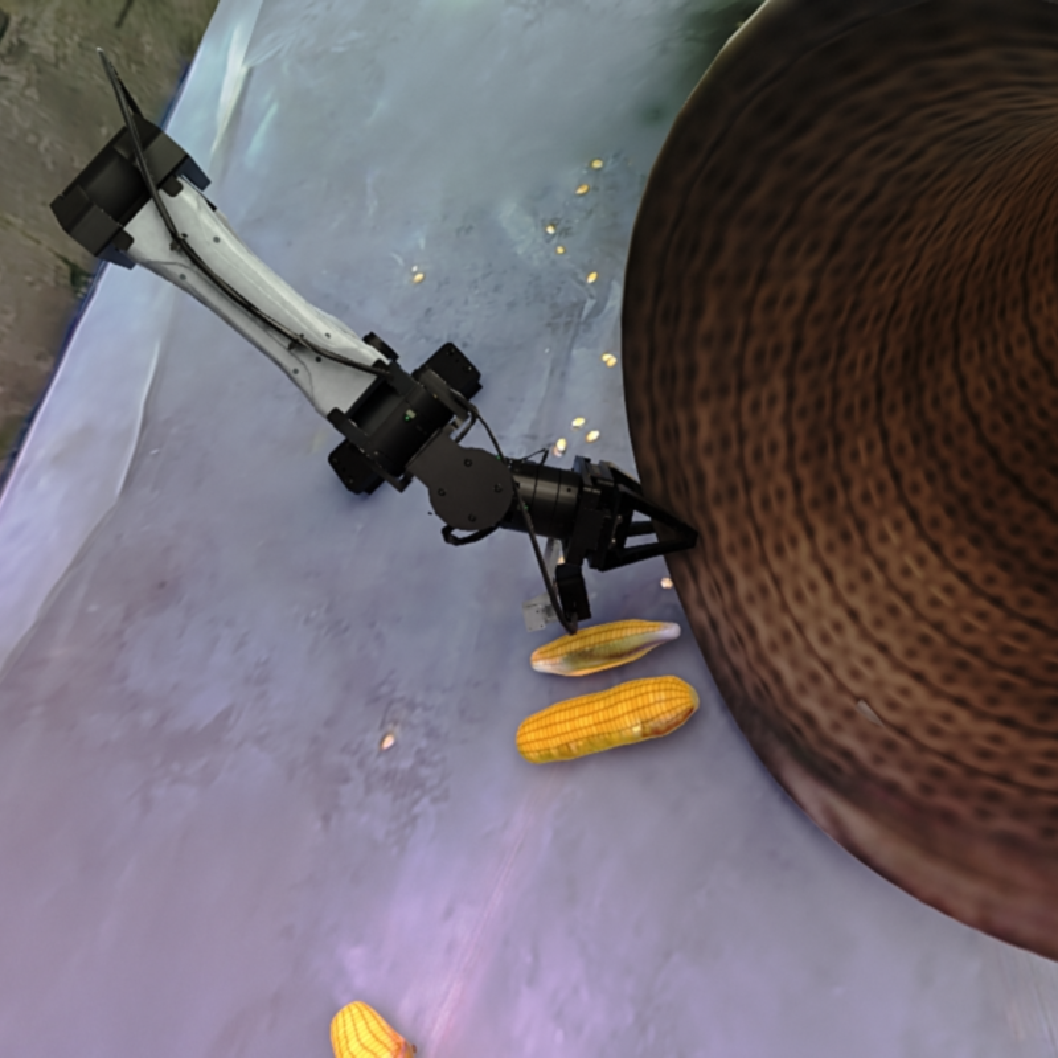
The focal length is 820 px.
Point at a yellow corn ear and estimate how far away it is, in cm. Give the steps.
Pixel: (648, 718)
Edges: (515, 741), (697, 695)
Apparent size = sqrt((697 - 515)^2 + (741 - 695)^2) = 188 px
True size ≈ 16.5 cm
Depth = focal length * true size / apparent size = 820 * 16.5 / 188 = 72.0 cm
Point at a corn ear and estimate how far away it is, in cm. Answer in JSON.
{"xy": [593, 656], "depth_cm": 72.4}
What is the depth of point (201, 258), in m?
0.547
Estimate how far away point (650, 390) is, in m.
0.587
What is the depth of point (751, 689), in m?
0.674
